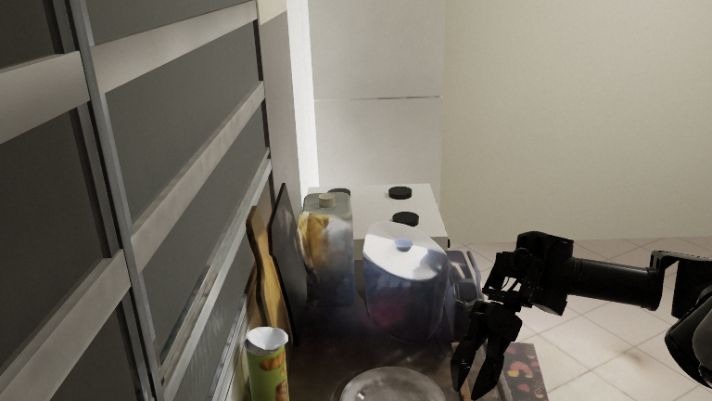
Operator: Give me the depth of the dark grey tray at (292, 275).
(A) 38 cm
(B) 75 cm
(C) 20 cm
(D) 146 cm
Robot: D
Operator: Where along the depth axis is the blue-purple container at (402, 282), counting from the camera?
(A) 131 cm
(B) 63 cm
(C) 566 cm
(D) 272 cm
Robot: A
Operator: How far does pixel (163, 221) lie from the point of view of this shot?
(A) 38 cm
(B) 21 cm
(C) 11 cm
(D) 69 cm
Robot: D
Operator: Which is closer: the green chips can at (263, 367), pixel (25, 374)?
(A) pixel (25, 374)
(B) the green chips can at (263, 367)
Robot: A
Operator: Hey, which is nearer the camera, pixel (317, 226) or pixel (152, 225)?
(A) pixel (152, 225)
(B) pixel (317, 226)
Robot: A
Operator: How far is the rectangular container at (330, 244) from me, looking through this camera?
(A) 147 cm
(B) 300 cm
(C) 72 cm
Robot: A
